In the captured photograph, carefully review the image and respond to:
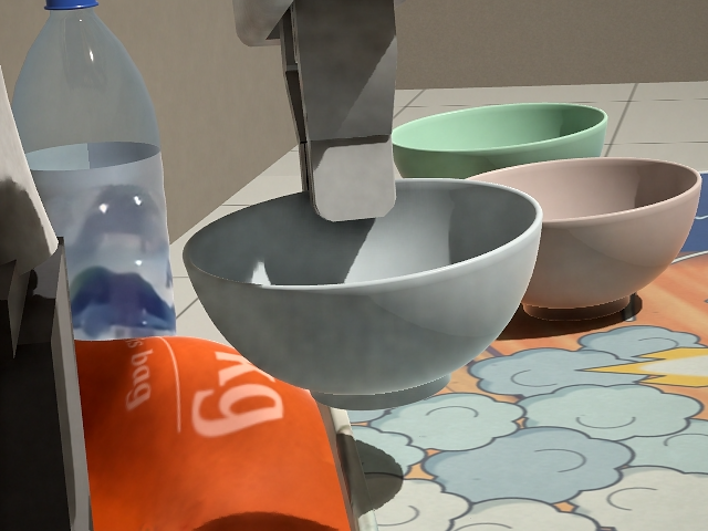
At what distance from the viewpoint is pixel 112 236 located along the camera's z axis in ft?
3.69

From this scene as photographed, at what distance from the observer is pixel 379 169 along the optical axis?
401 mm

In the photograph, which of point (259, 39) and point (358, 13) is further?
point (259, 39)

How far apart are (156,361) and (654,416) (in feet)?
1.30

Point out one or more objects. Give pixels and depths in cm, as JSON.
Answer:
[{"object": "bowl", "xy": [368, 323], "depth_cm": 35.2}]

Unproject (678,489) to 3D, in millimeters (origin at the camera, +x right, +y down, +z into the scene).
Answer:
(68, 47, 389)

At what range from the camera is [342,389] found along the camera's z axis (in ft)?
1.21

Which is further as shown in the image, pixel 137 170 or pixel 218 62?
pixel 218 62

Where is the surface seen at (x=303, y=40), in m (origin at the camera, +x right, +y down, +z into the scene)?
(-0.011, -0.047, 0.387)

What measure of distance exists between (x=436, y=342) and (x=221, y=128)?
163.5 cm

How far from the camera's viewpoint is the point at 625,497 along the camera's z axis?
0.39 metres

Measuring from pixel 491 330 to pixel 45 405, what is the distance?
211 mm

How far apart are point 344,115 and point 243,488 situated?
0.42 meters

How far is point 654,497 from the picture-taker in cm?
38.6

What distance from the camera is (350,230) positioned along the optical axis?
1.372 ft

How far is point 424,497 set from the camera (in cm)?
39.4

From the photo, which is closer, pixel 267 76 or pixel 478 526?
pixel 478 526

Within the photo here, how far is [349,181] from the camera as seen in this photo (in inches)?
15.77
